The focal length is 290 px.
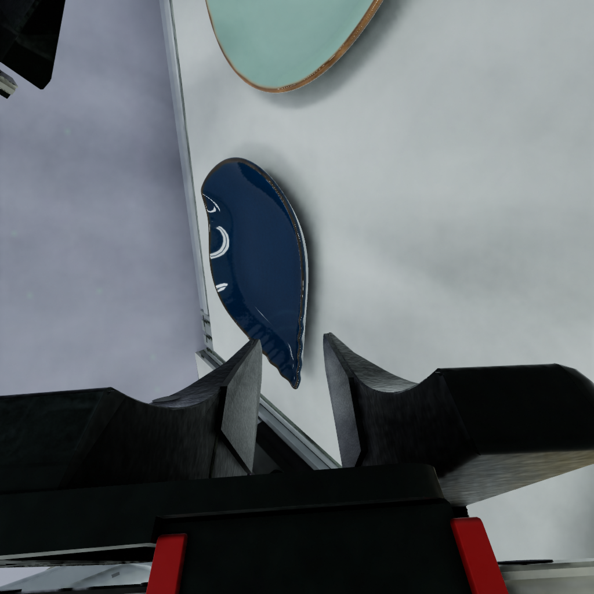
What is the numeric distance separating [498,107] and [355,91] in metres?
0.084

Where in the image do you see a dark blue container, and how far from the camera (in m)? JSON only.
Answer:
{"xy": [265, 261], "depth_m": 0.290}

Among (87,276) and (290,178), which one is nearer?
(290,178)

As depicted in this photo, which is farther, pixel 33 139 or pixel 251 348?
pixel 33 139

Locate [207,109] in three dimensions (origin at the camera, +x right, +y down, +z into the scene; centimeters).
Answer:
(-9.2, -19.5, 30.6)

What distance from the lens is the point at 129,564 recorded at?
0.238 meters

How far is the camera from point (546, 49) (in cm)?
11.9

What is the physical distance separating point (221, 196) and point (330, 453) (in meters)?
0.290

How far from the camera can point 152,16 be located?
34.9 cm

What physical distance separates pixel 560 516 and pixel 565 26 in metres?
0.235

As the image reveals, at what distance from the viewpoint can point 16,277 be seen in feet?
1.115

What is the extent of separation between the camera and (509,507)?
0.183 metres

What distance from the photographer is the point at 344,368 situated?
0.320ft

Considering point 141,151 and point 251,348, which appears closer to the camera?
point 251,348

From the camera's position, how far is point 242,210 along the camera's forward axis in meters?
0.294

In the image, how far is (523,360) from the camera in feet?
0.511

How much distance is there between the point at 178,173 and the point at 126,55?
0.134 meters

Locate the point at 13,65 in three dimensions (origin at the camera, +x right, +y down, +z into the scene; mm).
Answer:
(-152, -125, 158)
